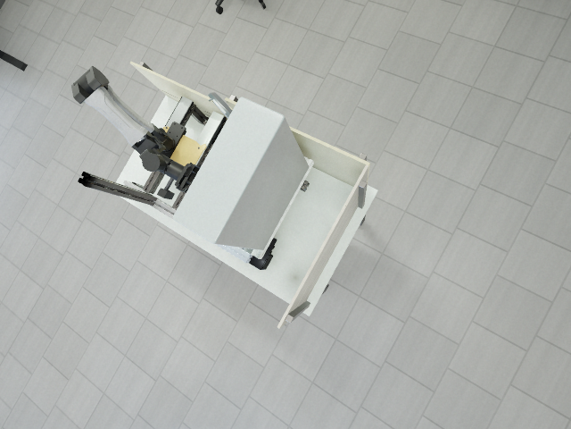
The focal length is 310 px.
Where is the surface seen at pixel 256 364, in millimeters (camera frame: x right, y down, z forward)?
(-190, 977, 2049)

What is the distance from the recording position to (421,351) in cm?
184.9

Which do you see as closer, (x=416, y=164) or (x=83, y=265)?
(x=416, y=164)

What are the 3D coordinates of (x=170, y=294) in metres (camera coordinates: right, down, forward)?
(-0.826, 0.575, 2.259)

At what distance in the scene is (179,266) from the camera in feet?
7.47

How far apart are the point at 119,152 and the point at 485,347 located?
2897mm

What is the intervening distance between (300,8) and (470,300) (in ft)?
7.72

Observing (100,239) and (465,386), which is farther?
(100,239)

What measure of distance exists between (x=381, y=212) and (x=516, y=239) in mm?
770

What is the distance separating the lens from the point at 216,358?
2.11m

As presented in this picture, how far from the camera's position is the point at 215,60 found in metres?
2.48

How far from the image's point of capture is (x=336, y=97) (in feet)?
7.25

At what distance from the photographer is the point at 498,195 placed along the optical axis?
1.89 metres

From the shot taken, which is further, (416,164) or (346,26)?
(346,26)

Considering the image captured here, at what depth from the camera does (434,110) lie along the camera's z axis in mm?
2047

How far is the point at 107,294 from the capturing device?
2373 millimetres

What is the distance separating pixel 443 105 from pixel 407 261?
1.04m

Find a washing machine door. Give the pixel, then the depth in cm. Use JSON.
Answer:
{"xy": [225, 107], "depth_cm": 101.3}
